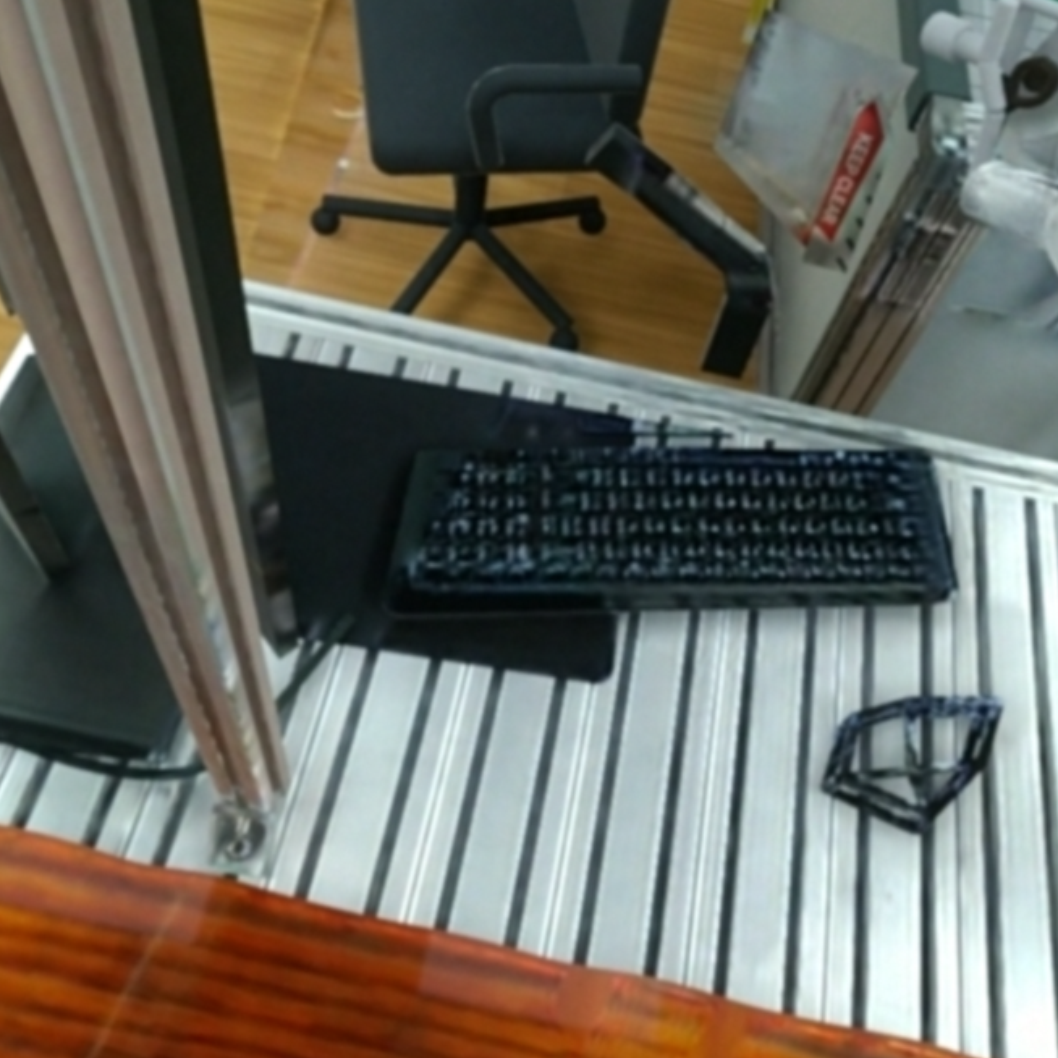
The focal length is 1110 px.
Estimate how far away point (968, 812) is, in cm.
69.3
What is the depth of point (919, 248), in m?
1.124
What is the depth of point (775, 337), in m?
1.780
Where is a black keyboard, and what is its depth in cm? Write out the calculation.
Location: (592, 520)
Endpoints: (396, 534), (946, 522)
Apparent size = √((946 − 396)² + (534 − 522)²) = 550 px
Real size ≈ 38.5 cm
Distance = focal length × real size ÷ apparent size = 1110 × 38.5 ÷ 550 = 77.7 cm
